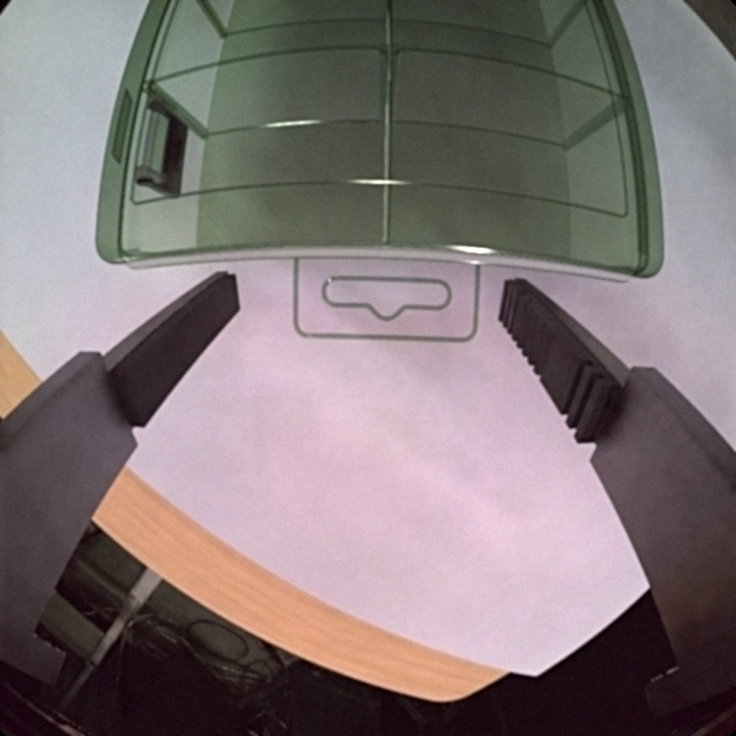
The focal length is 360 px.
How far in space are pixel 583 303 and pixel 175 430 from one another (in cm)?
19.5

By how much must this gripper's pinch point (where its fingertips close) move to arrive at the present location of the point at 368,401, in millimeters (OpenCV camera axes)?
(0, 35, 50)

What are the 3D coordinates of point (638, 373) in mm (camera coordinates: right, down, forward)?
(40, 1, 42)

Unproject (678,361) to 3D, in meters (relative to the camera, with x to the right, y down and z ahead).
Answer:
(0.165, -0.003, 0.139)

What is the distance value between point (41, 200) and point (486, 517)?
29.9cm

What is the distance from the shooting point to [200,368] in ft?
0.47

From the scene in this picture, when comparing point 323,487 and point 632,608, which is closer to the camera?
point 323,487

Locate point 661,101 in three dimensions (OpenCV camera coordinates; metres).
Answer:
(0.162, -0.147, 0.107)

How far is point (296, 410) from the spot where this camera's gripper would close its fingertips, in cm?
7.1

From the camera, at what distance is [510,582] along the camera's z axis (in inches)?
6.61

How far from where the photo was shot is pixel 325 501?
157 millimetres

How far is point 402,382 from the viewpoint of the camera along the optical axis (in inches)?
5.66

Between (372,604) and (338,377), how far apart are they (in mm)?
134

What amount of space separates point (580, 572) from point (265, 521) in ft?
0.62

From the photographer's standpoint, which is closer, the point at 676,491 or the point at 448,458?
the point at 676,491

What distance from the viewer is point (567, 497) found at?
0.15 metres

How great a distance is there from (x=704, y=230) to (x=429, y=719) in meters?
1.31

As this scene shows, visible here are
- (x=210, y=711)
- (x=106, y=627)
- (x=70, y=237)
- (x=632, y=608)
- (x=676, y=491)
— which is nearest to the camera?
(x=676, y=491)

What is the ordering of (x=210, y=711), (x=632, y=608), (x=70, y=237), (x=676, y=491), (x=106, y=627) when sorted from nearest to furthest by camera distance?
(x=676, y=491)
(x=70, y=237)
(x=632, y=608)
(x=210, y=711)
(x=106, y=627)

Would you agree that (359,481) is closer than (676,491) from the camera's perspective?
No

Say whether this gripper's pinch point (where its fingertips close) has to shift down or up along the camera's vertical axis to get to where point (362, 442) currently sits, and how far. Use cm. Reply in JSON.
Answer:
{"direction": "down", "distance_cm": 5.3}

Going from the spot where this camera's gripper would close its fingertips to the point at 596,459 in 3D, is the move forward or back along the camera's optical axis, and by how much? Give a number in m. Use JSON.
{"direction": "back", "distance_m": 0.045}

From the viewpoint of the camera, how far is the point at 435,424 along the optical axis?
5.79 inches

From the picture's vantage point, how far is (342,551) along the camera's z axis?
6.42 inches

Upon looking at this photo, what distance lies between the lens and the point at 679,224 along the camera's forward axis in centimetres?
12.3

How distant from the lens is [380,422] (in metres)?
0.15

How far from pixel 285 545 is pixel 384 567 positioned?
53 millimetres
